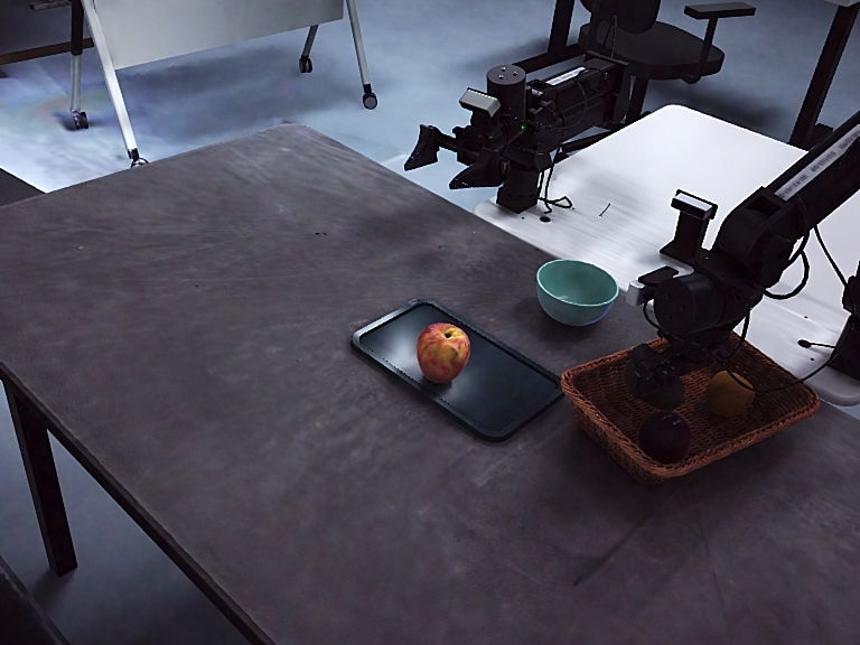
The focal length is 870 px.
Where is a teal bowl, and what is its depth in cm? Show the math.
Position in the image: (594, 290)
Edge pixels: (537, 292), (617, 292)
Apparent size = 617 − 537 = 80 px
Real size ≈ 11.8 cm
Distance from the camera = focal length × real size / apparent size = 870 × 11.8 / 80 = 128.3 cm
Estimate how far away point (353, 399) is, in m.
1.100
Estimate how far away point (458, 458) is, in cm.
103.3
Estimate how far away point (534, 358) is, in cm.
120.2
